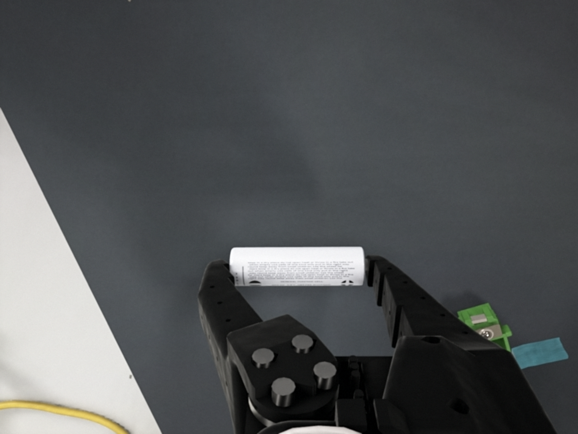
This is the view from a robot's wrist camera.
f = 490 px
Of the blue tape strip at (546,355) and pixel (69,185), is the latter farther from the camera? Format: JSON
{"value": false}
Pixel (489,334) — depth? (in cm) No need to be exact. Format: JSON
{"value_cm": 22}
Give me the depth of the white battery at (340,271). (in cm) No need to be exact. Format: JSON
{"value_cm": 18}
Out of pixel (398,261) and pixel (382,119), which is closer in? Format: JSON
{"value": "pixel (382,119)"}
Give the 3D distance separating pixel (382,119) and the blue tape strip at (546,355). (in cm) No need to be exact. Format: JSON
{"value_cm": 15}
